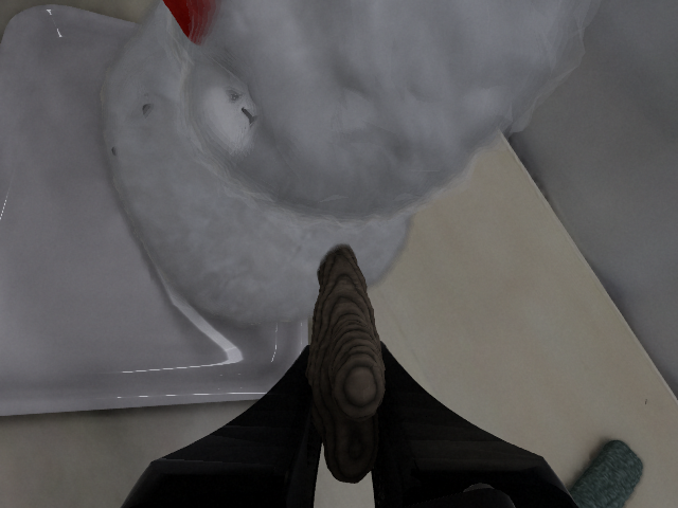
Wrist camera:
Where along the depth axis is the surface at (132, 262), counting from the camera?

The range from the camera to the surface at (132, 262) is 224 mm.

I want to know how far the surface at (575, 269) is from the camera.

The scene depth at the surface at (575, 269) is 368 mm.

How far is the surface at (199, 387) from where the picture was taken?

The image puts the surface at (199, 387) at a depth of 209 mm.

Which of these is closer to the viewer: the surface at (23, 252) or the surface at (444, 250)?

Of the surface at (23, 252) and the surface at (444, 250), the camera is closer to the surface at (23, 252).

is the surface at (235, 341) behind the surface at (428, 369) depth-wise

no

Compute the norm of the vector from the surface at (199, 387) to the surface at (575, 269).

The estimated distance from the surface at (575, 269) to the surface at (199, 387) is 365 mm.

